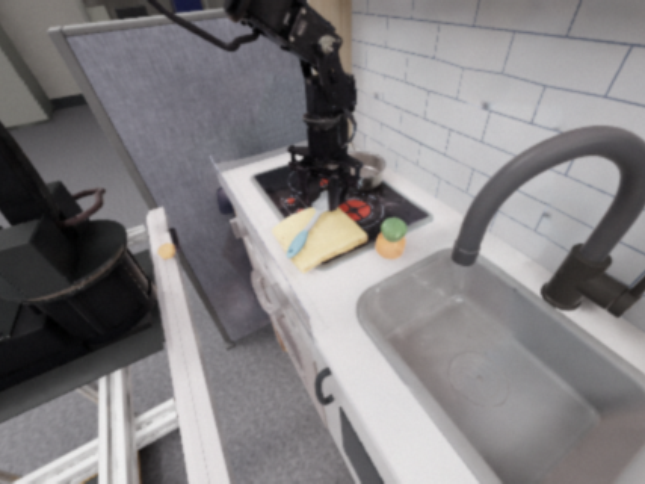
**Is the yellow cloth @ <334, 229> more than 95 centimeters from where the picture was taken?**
no

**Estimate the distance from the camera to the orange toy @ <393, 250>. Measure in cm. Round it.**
37 centimeters

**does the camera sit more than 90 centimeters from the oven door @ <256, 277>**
no

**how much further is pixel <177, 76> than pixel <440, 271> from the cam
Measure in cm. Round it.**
15 centimeters

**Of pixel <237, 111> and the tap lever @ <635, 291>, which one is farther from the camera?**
pixel <237, 111>

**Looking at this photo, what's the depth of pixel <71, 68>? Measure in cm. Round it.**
46 centimeters

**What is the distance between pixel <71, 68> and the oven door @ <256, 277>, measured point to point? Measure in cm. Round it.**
43 centimeters

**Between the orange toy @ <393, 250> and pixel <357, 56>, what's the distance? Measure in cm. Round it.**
36 centimeters

